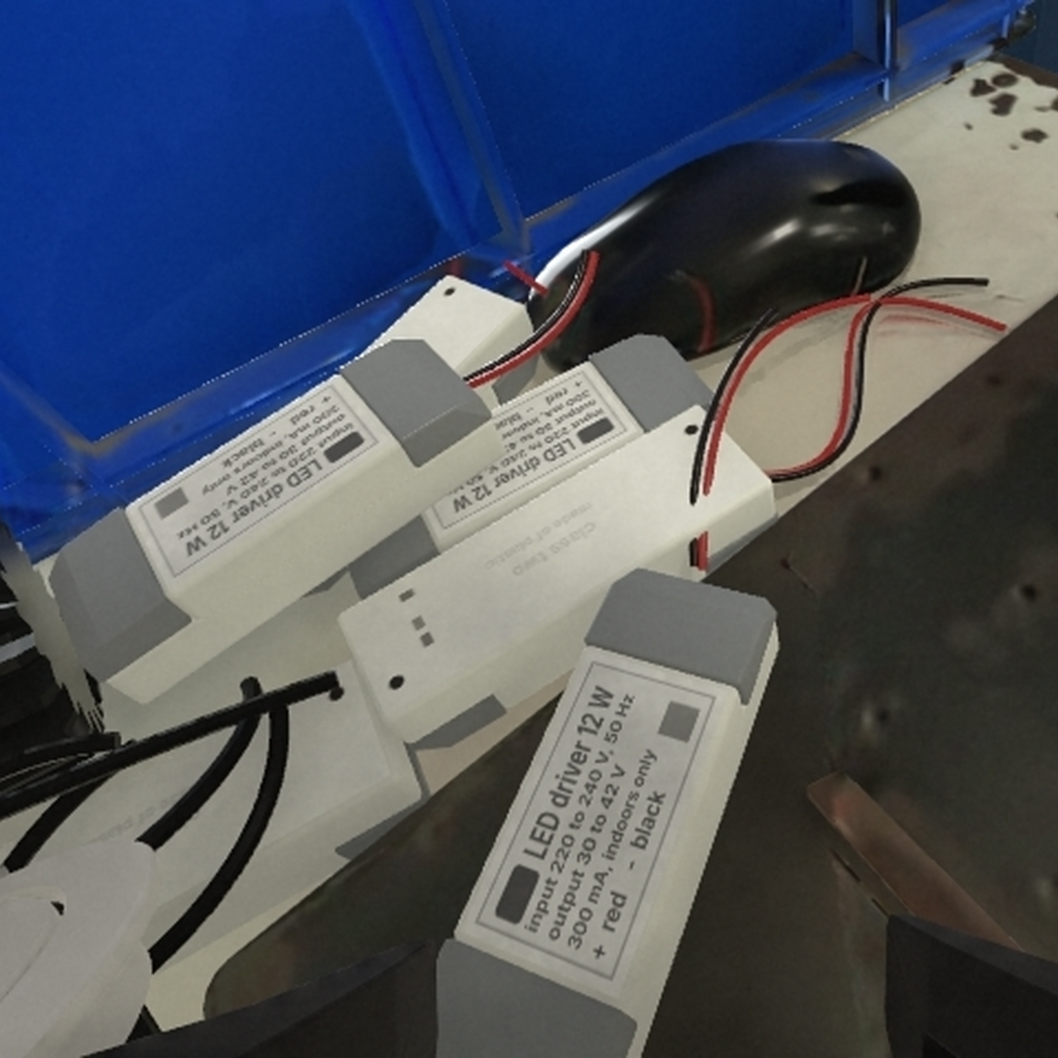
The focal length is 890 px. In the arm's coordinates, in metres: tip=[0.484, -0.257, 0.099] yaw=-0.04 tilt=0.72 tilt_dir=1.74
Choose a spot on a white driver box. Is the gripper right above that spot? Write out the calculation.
White driver box: at (565, 854)
Going straight down, the gripper lands at: (710, 1022)
Error right in the image ≈ -0.019 m
Error up in the image ≈ 0.021 m
Image right, in the arm's axes = (cos(yaw), sin(yaw)) = (cos(-0.04), sin(-0.04)) = (0.999, -0.040)
Image up, in the arm's axes = (-sin(yaw), cos(yaw)) = (0.040, 0.999)
Move = error right × image right + error up × image up = -0.019 × (0.999, -0.040) + 0.021 × (0.040, 0.999) = (-0.018, 0.022) m
Target = tip + move = (0.484, -0.257) + (-0.018, 0.022) = (0.466, -0.235) m
Distance to move = √((-0.018)² + 0.022²) = 0.028 m
Lined up (within 0.02 m)? 0.028 ≥ 0.02, so no
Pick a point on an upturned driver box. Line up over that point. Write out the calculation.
Upturned driver box: at (486, 653)
Going straight down, the gripper lands at: (710, 1022)
Error right in the image ≈ -0.041 m
Error up in the image ≈ 0.063 m
Image right, in the arm's axes = (cos(yaw), sin(yaw)) = (cos(-0.04), sin(-0.04)) = (0.999, -0.040)
Image up, in the arm's axes = (-sin(yaw), cos(yaw)) = (0.040, 0.999)
Move = error right × image right + error up × image up = -0.041 × (0.999, -0.040) + 0.063 × (0.040, 0.999) = (-0.038, 0.065) m
Target = tip + move = (0.484, -0.257) + (-0.038, 0.065) = (0.446, -0.192) m
Distance to move = √((-0.038)² + 0.065²) = 0.075 m
Lined up before moving (within 0.02 m)? 0.075 ≥ 0.02, so no
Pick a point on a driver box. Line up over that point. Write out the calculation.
Driver box: at (571, 406)
Going straight down, the gripper lands at: (710, 1022)
Error right in the image ≈ -0.026 m
Error up in the image ≈ 0.126 m
Image right, in the arm's axes = (cos(yaw), sin(yaw)) = (cos(-0.04), sin(-0.04)) = (0.999, -0.040)
Image up, in the arm's axes = (-sin(yaw), cos(yaw)) = (0.040, 0.999)
Move = error right × image right + error up × image up = -0.026 × (0.999, -0.040) + 0.126 × (0.040, 0.999) = (-0.021, 0.127) m
Target = tip + move = (0.484, -0.257) + (-0.021, 0.127) = (0.463, -0.130) m
Distance to move = √((-0.021)² + 0.127²) = 0.129 m
Lined up before moving (within 0.02 m)? 0.129 ≥ 0.02, so no
